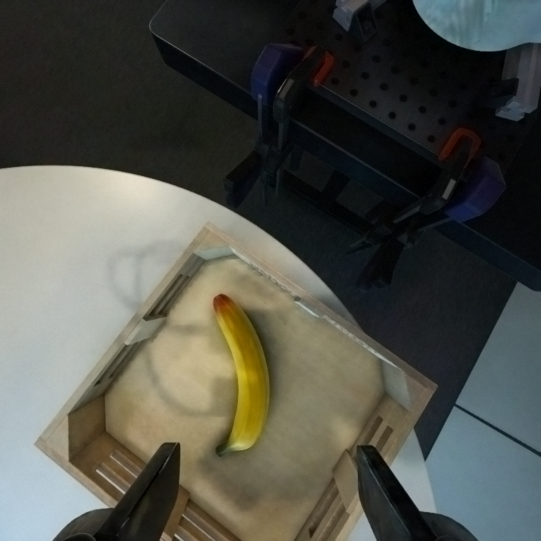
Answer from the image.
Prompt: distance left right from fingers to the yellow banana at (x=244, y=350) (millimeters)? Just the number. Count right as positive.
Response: -27

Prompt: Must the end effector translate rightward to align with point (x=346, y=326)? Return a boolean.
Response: True

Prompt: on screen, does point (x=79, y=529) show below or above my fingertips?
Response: Below

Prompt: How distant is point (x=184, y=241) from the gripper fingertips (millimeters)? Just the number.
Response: 257

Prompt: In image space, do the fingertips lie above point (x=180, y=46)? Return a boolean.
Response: False

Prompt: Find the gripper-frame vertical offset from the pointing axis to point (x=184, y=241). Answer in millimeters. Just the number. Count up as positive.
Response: 144

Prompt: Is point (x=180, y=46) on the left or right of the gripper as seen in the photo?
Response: left

